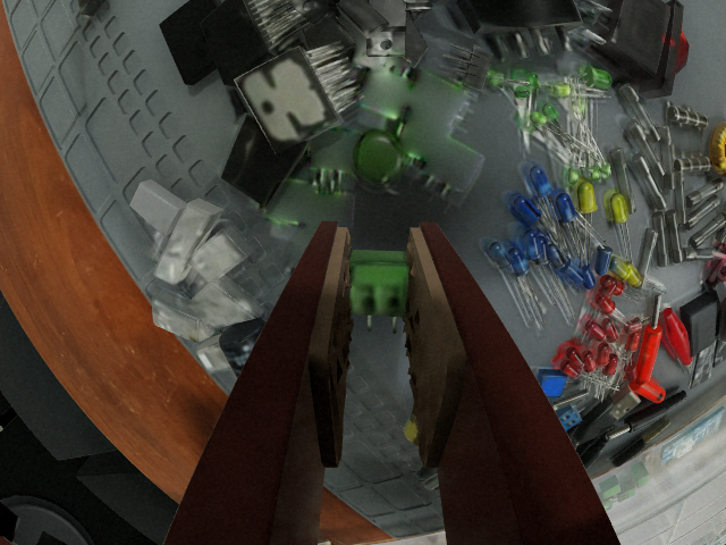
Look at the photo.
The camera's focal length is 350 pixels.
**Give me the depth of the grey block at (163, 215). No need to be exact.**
Roughly 10 centimetres.

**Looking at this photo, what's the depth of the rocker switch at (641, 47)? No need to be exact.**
Roughly 6 centimetres.

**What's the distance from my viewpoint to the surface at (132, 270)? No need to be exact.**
Roughly 12 centimetres.

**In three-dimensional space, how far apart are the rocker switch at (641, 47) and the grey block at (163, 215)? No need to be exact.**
Roughly 15 centimetres.

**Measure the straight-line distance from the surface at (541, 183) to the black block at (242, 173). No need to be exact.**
Roughly 9 centimetres.

